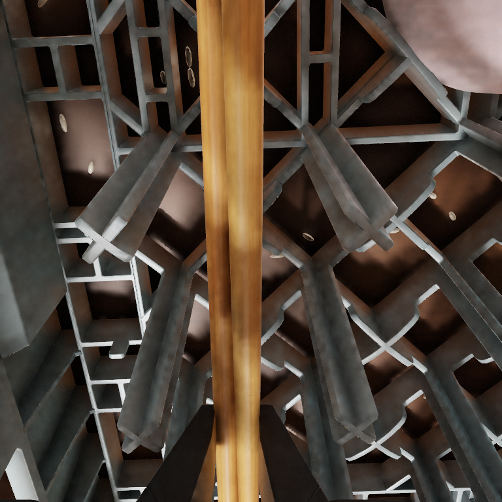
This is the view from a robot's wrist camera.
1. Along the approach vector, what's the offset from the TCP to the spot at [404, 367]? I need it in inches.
3.0 in or so.
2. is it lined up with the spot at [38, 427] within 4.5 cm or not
no
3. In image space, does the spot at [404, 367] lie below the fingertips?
No.
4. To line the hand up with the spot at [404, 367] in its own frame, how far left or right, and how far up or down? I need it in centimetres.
You'd move 7.7 cm to the right and 4.4 cm down.
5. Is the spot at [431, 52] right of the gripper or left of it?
I'd say right.
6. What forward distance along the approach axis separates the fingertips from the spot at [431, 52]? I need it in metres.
0.038 m in the pointing direction.
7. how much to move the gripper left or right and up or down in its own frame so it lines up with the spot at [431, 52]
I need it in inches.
The sideways and vertical offset from the gripper's axis to the spot at [431, 52] is 2.1 in to the right and 3.8 in up.
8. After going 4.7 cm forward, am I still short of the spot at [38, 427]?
no
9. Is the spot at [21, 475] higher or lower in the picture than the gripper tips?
The spot at [21, 475] is lower in the picture.
